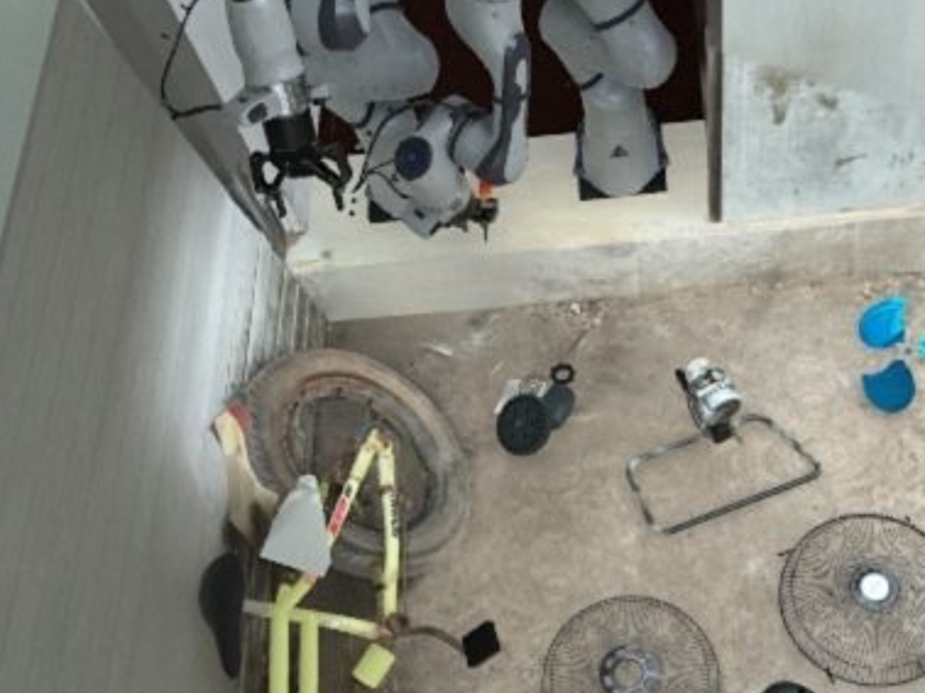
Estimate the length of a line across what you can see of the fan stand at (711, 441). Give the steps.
Real size: about 29.6 cm
Edge pixels: (629, 483), (768, 414)
Size in the image = sqrt((768 - 629)^2 + (483 - 414)^2) = 155 px
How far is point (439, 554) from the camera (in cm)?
202.7
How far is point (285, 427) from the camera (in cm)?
196.6
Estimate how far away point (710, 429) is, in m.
2.001
